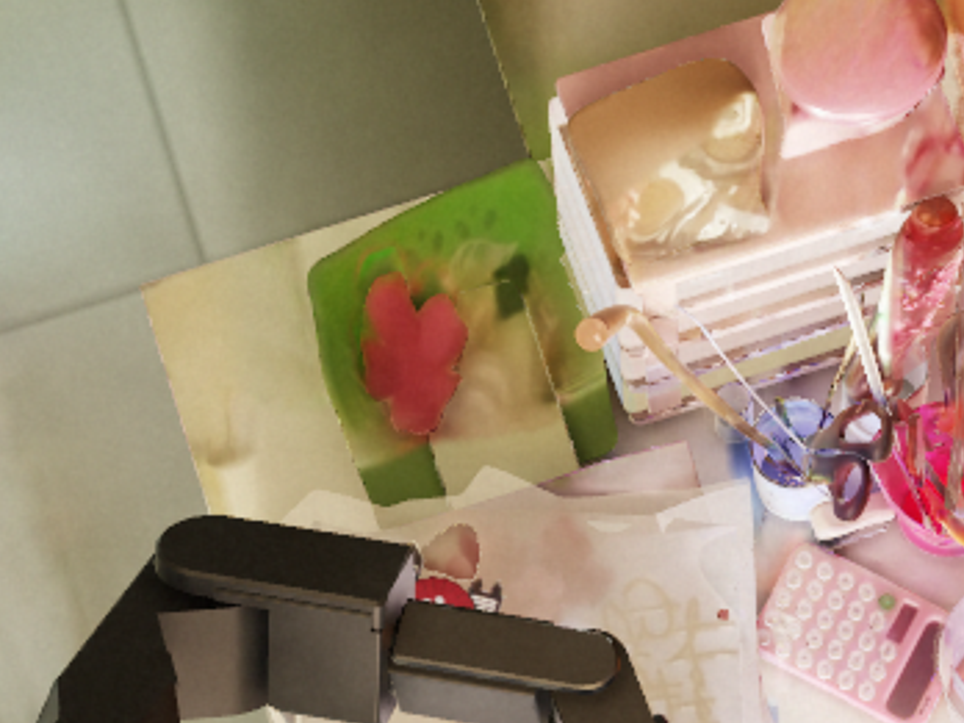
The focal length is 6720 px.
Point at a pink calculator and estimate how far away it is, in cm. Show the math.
Location: (801, 619)
Edge pixels: (830, 692), (889, 580)
Size in the image = √((889 - 830)² + (692 - 580)²) = 127 px
Physical size ≈ 9.0 cm
Depth = focal length × physical size / size in the image = 6720 × 9.0 / 127 = 476.2 cm
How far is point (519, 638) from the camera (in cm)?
440.4
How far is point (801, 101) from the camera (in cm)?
450.1
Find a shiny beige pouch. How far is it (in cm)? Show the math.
Location: (696, 117)
Edge pixels: (593, 192), (763, 135)
Size in the image = √((763 - 593)² + (192 - 135)²) = 179 px
Physical size ≈ 12.1 cm
Depth = focal length × physical size / size in the image = 6720 × 12.1 / 179 = 454.3 cm
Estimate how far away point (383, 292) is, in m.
4.730
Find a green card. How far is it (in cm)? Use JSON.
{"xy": [394, 325], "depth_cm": 472.5}
